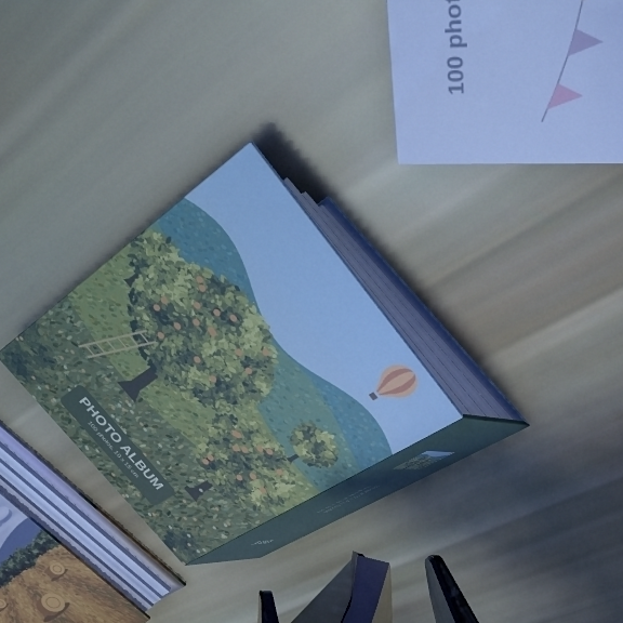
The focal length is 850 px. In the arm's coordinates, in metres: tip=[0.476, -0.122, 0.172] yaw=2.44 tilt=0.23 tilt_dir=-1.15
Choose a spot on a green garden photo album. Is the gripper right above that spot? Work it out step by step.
Green garden photo album: at (236, 418)
Going straight down, the gripper lands at: (602, 103)
Error right in the picture ≈ -0.139 m
Error up in the picture ≈ -0.147 m
Picture right, in the arm's axes = (cos(yaw), sin(yaw)) = (cos(2.44), sin(2.44)) = (-0.764, 0.645)
Picture up, in the arm's axes = (-sin(yaw), cos(yaw)) = (-0.645, -0.764)
Move = error right · picture right + error up · picture up = -0.139 · (-0.764, 0.645) + (-0.147) · (-0.645, -0.764) = (0.201, 0.023) m
Goal = tip + move = (0.476, -0.122) + (0.201, 0.023) = (0.677, -0.099) m
Length of the move = √(0.201² + 0.023²) = 0.202 m
Lined up (within 0.02 m)? 0.202 ≥ 0.02, so no
